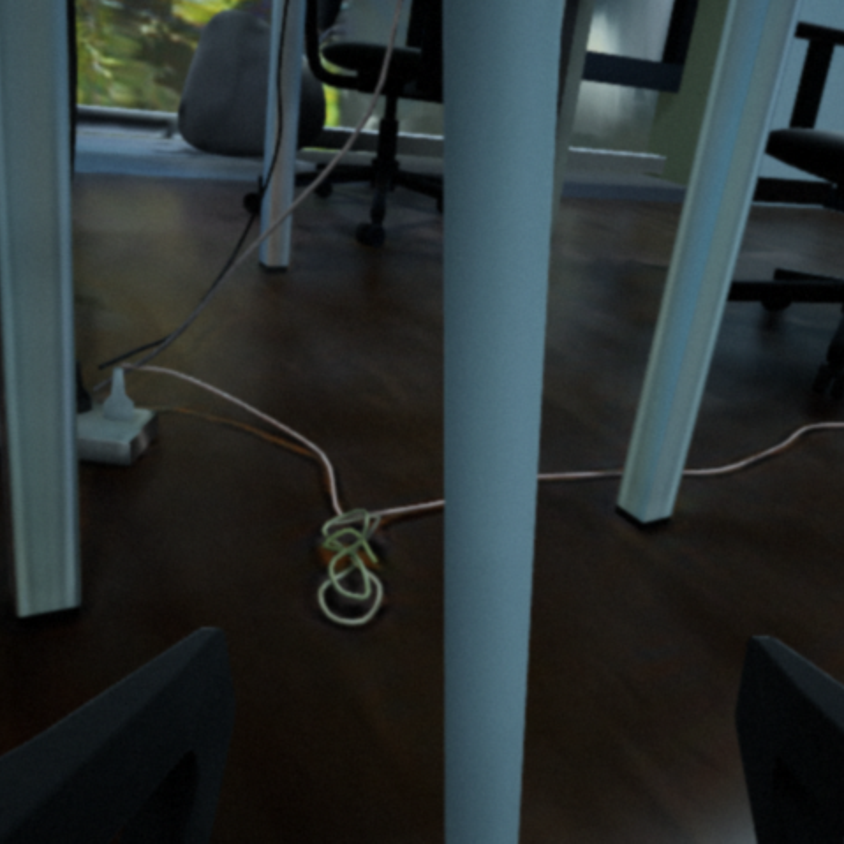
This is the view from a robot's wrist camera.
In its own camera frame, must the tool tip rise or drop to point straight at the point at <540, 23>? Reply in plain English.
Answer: Up, toward the point at <540, 23>.
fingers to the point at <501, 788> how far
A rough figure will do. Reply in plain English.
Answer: About 9 centimetres.
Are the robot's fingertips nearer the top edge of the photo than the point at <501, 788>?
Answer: Yes.
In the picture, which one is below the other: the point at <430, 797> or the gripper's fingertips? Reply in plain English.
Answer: The point at <430, 797> appears below the gripper's fingertips in the picture.
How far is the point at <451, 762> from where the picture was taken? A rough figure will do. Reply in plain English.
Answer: Approximately 19 centimetres.
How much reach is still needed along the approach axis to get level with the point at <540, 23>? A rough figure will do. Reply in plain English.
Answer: The point at <540, 23>: 5 centimetres.
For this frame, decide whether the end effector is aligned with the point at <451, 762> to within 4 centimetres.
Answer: No.
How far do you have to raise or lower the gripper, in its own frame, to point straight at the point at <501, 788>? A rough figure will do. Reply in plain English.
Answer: It's 7 centimetres down.
